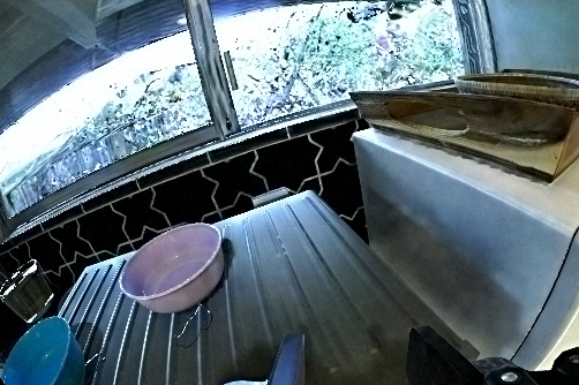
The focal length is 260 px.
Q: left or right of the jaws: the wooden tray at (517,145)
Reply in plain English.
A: In this image, the wooden tray at (517,145) sits on the gripper's right.
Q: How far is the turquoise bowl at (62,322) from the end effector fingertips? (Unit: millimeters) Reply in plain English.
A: The distance from the fingertips to the turquoise bowl at (62,322) is 264 millimeters.
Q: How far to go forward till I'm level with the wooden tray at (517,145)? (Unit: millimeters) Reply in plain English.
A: Along where the gripper points, the separation between its tips and the wooden tray at (517,145) is 79 millimeters.
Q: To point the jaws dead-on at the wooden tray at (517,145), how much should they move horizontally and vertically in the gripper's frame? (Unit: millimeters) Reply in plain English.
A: The in-plane displacement from the gripper axis to the wooden tray at (517,145) amounts to 149 millimeters right and 100 millimeters up.
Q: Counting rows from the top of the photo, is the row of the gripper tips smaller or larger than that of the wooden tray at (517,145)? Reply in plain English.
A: The row number is larger for the gripper tips.
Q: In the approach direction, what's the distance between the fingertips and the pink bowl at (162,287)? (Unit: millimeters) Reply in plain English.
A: For the fingertips to be even with the pink bowl at (162,287), the arm must advance 147 millimeters.
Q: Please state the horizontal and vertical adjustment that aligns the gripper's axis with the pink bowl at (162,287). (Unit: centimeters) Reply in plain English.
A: The alignment correction needed for the pink bowl at (162,287) in the gripper frame is 17.7 centimeters left and 3.2 centimeters down.
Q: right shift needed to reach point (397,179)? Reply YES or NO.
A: YES
